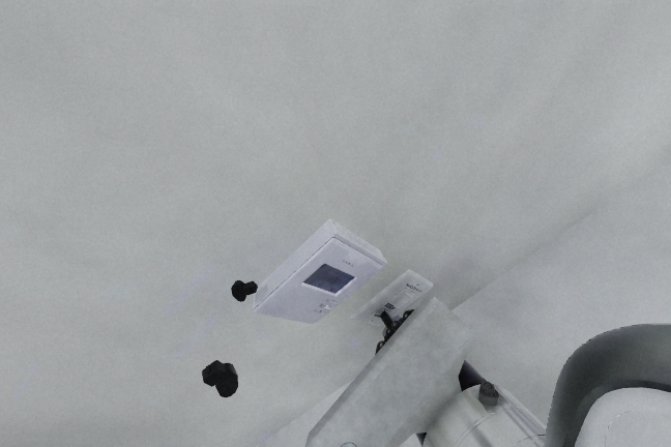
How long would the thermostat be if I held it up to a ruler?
Judging from the image, the thermostat is about 119 millimeters long.
